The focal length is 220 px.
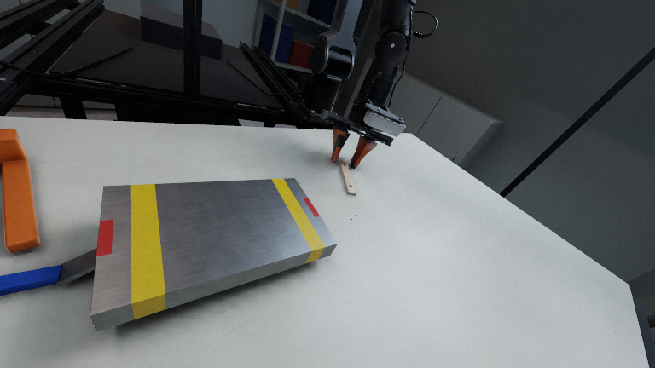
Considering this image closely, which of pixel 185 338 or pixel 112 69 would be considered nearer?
pixel 185 338

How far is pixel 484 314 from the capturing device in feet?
1.007

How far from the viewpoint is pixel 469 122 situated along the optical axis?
1.573 m

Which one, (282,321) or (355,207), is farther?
(355,207)

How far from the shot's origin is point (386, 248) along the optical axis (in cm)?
34.0

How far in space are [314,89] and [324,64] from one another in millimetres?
68

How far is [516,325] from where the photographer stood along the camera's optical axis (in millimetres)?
312

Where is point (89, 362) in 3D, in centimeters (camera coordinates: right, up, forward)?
(-16.1, -12.1, 15.2)

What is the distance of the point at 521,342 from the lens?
293 mm

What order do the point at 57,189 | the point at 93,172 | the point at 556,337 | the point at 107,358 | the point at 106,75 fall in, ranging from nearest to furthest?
the point at 107,358 → the point at 57,189 → the point at 93,172 → the point at 556,337 → the point at 106,75

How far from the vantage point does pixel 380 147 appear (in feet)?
2.169

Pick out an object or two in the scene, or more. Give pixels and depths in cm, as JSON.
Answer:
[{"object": "pallet jack", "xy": [23, 210], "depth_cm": 19.6}, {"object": "wooden stick", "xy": [346, 174], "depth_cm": 45.6}, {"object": "grey slab", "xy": [145, 254], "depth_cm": 17.3}]

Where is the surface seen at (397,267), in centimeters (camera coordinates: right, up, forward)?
(9.9, -11.8, 31.8)

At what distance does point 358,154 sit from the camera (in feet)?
1.600

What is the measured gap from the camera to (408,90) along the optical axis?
1.838 meters

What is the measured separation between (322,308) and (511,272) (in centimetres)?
38.0

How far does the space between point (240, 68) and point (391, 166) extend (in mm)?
690

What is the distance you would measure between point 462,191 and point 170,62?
92.2 centimetres
